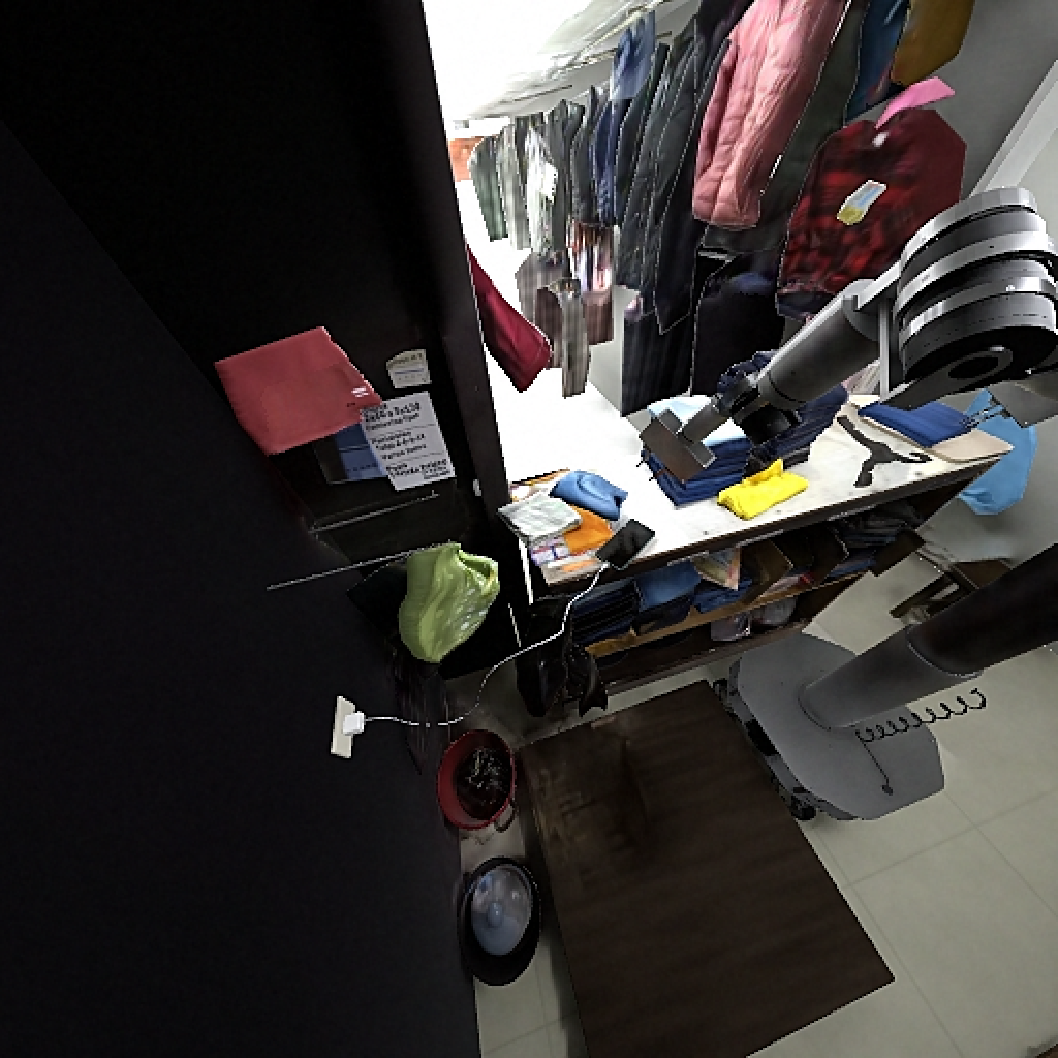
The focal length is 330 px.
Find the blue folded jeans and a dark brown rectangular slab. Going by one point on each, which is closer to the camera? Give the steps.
Blue folded jeans: at (575, 490), depth ≈ 91.6 cm
Dark brown rectangular slab: at (699, 945), depth ≈ 105.9 cm
Compare the depths: 91.6 < 105.9
Closer: blue folded jeans
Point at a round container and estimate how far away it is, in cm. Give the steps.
Location: (492, 895)
Edge pixels: (471, 909), (531, 909)
Span in the image = 531 - 471 = 60 px
Actual span ≈ 19.9 cm
Distance from the camera = focal length · actual span / span in the image = 330 · 19.9 / 60 = 109.4 cm
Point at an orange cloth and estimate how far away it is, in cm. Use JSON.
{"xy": [581, 538], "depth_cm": 84.1}
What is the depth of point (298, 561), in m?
0.761
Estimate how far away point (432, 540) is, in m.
1.069
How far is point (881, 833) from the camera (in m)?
1.318
